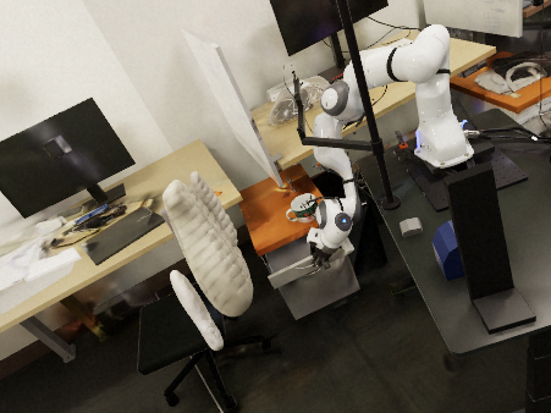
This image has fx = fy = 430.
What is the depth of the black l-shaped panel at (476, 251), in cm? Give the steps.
True size ≈ 10.2 cm
Endpoints: (460, 256), (505, 243)
Size in the image = √((505 − 460)² + (256 − 243)²) = 47 px
Depth = focal length × true size ÷ size in the image = 430 × 10.2 ÷ 47 = 93.3 cm
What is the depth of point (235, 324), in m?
2.48
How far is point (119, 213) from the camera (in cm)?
210.9
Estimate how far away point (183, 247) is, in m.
1.54
